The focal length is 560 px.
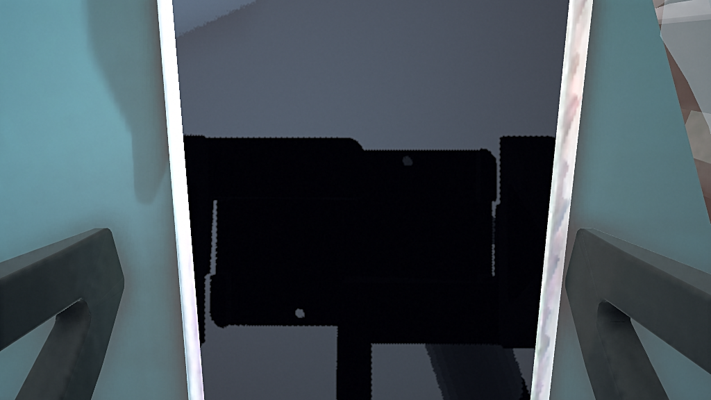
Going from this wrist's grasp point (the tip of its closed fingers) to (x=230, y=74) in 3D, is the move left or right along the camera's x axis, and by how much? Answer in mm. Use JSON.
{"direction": "left", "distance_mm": 21}

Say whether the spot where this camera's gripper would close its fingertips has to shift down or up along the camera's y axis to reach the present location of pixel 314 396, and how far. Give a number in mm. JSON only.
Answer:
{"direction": "down", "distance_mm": 31}

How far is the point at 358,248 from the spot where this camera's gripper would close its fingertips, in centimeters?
0.3

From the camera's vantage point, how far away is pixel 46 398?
90 mm

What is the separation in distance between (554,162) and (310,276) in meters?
0.052

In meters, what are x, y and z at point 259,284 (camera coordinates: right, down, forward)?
(-0.019, 0.017, 0.113)

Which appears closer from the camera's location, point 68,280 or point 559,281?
point 68,280

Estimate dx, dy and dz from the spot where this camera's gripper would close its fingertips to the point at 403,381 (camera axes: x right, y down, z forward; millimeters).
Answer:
(12, 27, 7)

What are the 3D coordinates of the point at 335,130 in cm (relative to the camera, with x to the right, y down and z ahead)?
(-0.4, -1.3, 10.5)

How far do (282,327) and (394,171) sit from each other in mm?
39

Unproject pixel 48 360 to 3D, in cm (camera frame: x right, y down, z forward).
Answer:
(-5.1, 2.7, 9.4)

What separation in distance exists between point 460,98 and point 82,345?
8.0 centimetres

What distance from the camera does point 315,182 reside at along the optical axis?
0.352 ft

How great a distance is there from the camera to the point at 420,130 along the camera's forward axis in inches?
4.11

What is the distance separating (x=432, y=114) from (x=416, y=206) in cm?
1.8

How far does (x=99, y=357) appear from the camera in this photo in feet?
0.336

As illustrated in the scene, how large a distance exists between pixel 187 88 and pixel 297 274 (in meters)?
0.041

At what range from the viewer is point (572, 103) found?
0.103m

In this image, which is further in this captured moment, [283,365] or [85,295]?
[283,365]

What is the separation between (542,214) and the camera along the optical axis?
0.108 metres

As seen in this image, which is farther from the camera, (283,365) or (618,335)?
(283,365)

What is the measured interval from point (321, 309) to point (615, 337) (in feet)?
0.179

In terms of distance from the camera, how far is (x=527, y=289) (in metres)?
0.112

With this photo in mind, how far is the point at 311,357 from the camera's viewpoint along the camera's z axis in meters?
0.117

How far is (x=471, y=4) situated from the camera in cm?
9.9
